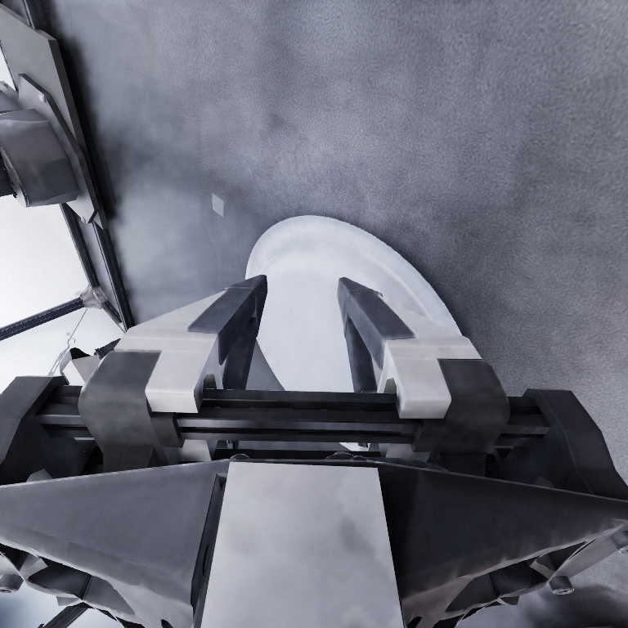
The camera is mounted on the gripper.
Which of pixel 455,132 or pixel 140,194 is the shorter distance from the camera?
pixel 455,132
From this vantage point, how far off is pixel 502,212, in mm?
183 mm
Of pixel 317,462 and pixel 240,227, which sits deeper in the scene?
pixel 240,227
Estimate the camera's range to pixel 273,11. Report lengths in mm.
221 mm
